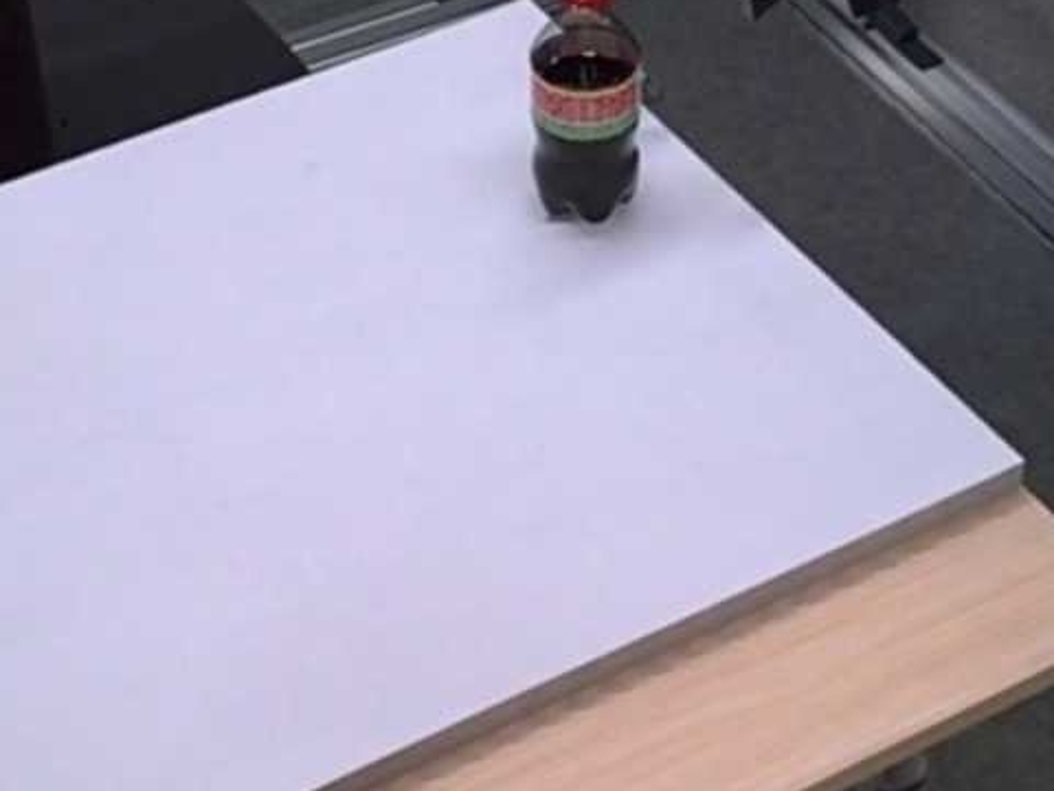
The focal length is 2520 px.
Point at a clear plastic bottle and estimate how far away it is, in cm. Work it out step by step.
Position in the image: (593, 181)
Edges: (531, 105), (640, 105)
Size in the image = 640 - 531 = 109 px
Actual size ≈ 6.1 cm
Distance = focal length · actual size / size in the image = 2520 · 6.1 / 109 = 141.0 cm
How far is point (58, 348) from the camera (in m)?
1.388
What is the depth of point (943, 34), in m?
2.723
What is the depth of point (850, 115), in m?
2.622
